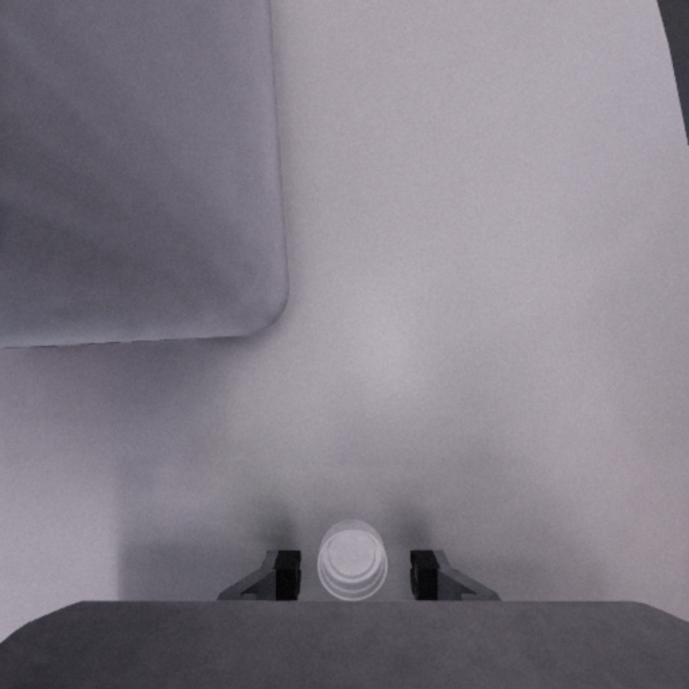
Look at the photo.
Q1. How far back from the lens is point (x=407, y=676)? In mm, please.
A1. 90

Q2. Nearer to camera: the clear short cylinder at pixel (x=349, y=572), or point (x=607, y=603)?
A2. point (x=607, y=603)

Q3. How far is point (x=263, y=591) from where the picture was taken? In mm, please.
A3. 142

Q4. What's the z-distance of point (x=339, y=673) from the camera? In mm, please.
A4. 91

Q5. Find the depth of point (x=362, y=665). In mm, please.
A5. 93

